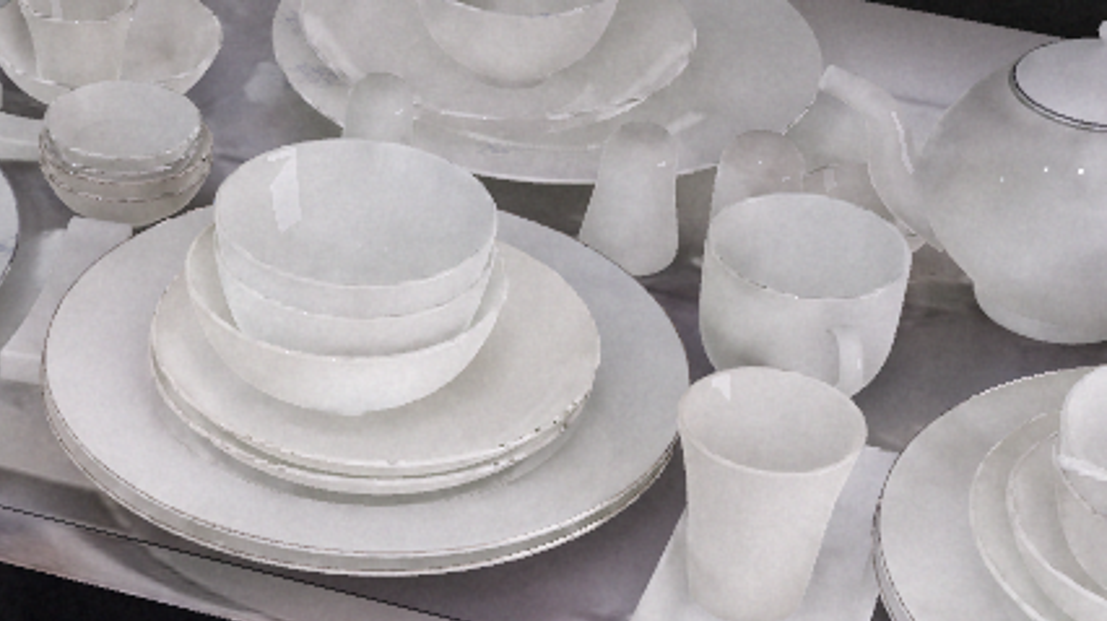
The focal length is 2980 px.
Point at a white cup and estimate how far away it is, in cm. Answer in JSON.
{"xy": [812, 258], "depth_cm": 130.9}
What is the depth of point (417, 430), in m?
1.219
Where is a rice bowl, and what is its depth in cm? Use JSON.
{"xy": [393, 258], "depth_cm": 124.7}
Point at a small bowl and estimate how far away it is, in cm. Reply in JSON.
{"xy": [84, 123], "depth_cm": 140.4}
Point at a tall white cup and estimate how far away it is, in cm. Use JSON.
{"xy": [801, 443], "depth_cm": 116.8}
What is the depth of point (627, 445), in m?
1.209
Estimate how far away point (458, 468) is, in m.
1.204
